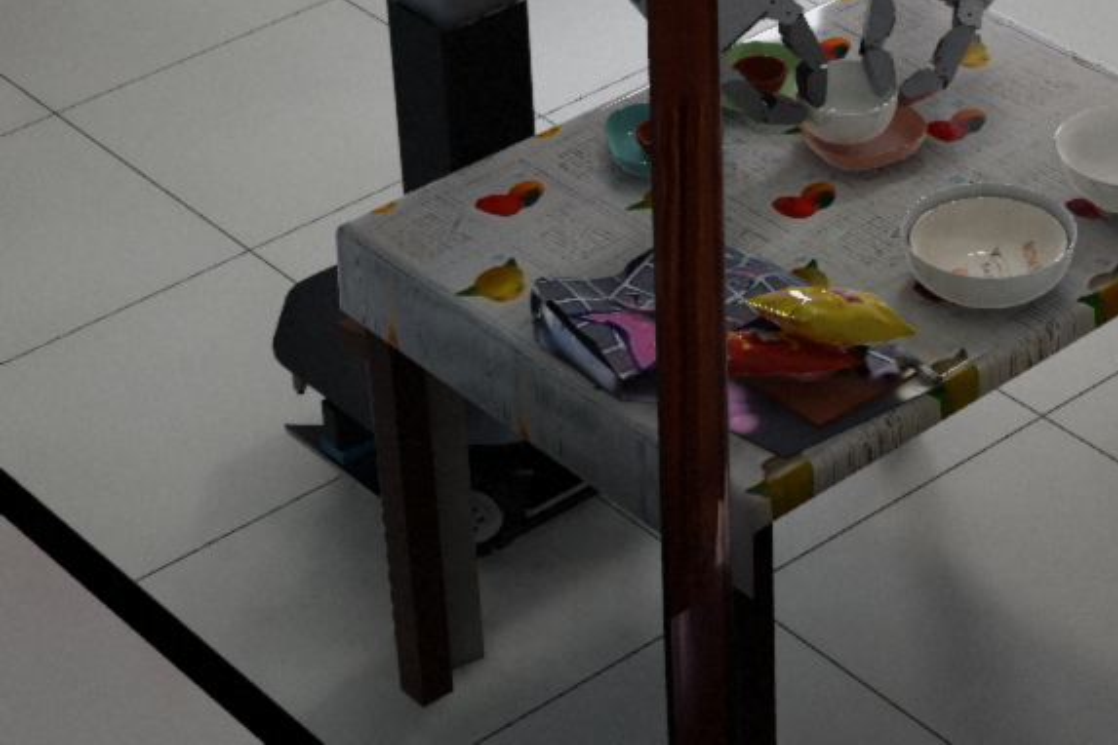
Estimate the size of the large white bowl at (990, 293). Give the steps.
Real size ≈ 19.8 cm
Edges: (903, 245), (1075, 245)
Size in pixels = 1075 - 903 = 172 px
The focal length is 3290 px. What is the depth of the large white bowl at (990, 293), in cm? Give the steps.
Distance from the camera = focal length · real size / size in pixels = 3290 · 19.8 / 172 = 378.7 cm
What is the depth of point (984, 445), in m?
4.758
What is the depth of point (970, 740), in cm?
423.7
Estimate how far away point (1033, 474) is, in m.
4.696
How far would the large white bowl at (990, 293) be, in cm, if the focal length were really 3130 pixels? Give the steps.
Distance from the camera = focal length · real size / size in pixels = 3130 · 19.8 / 172 = 360.3 cm
